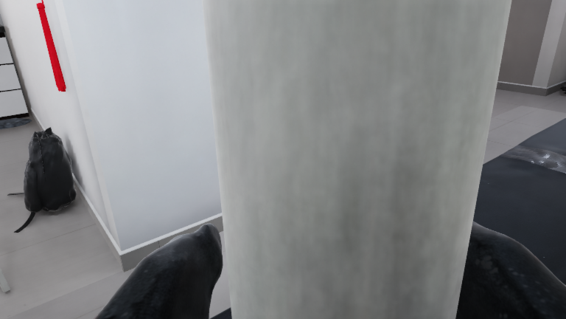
point (466, 179) or point (502, 179) in front: point (466, 179)
point (105, 191) camera range: 4.6 ft
camera-to-point (32, 294) distance: 4.6 ft
point (105, 191)–point (32, 294) distance: 1.5 ft
distance from point (535, 278) to point (502, 179): 1.6 ft
larger camera distance point (90, 108) or point (535, 278): point (90, 108)
depth at point (199, 221): 5.5 ft
